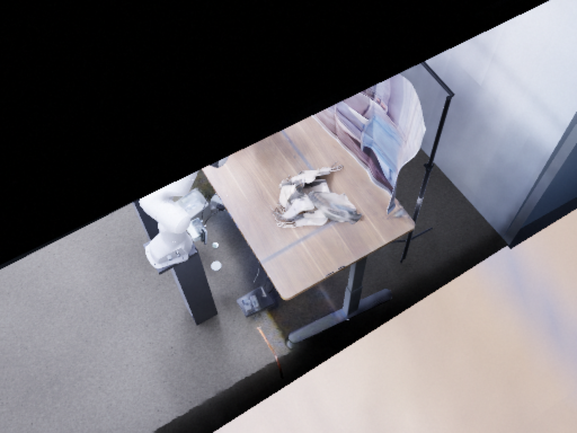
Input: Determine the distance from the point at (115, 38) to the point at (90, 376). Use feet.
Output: 8.4
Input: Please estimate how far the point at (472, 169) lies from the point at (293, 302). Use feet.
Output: 4.5
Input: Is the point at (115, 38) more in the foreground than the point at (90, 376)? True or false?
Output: True
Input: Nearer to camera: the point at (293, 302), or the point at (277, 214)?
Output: point at (277, 214)
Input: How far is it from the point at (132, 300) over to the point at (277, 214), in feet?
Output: 4.1
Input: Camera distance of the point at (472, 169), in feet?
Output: 13.5
